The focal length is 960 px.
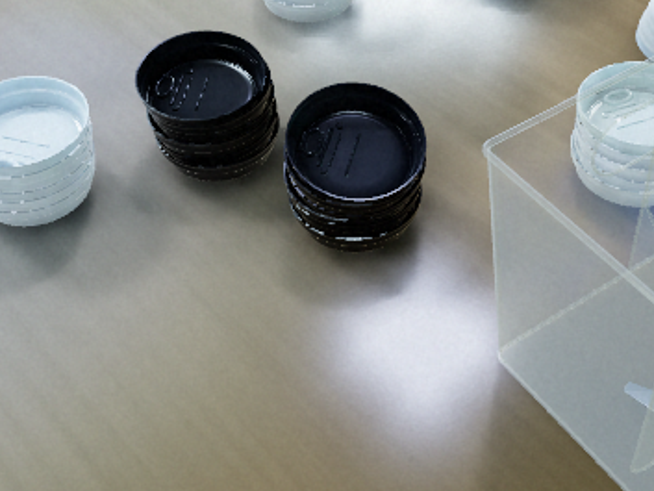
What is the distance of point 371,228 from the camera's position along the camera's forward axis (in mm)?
568

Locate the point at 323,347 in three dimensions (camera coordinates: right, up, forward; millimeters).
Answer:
(-2, -57, 540)

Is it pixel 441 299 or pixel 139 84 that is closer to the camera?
pixel 441 299

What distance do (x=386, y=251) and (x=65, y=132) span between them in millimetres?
211

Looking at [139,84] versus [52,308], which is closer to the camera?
[52,308]

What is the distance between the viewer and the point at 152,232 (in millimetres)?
604

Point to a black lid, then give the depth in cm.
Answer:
[369,125], 58.9 cm

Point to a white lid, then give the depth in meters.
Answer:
(49, 125), 0.608 meters

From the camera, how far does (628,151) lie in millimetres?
578

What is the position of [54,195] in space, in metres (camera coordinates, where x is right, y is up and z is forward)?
(-0.165, 0.030, 0.591)

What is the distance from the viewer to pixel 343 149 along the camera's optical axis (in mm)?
581

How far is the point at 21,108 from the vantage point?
621 mm

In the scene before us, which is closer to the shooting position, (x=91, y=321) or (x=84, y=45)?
(x=91, y=321)

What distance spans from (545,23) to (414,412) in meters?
0.363

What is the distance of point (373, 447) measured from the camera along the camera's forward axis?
496mm

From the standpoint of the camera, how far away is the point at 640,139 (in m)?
0.598

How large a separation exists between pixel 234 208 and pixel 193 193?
0.031 metres

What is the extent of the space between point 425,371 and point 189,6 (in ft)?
1.265

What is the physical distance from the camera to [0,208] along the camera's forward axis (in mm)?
592
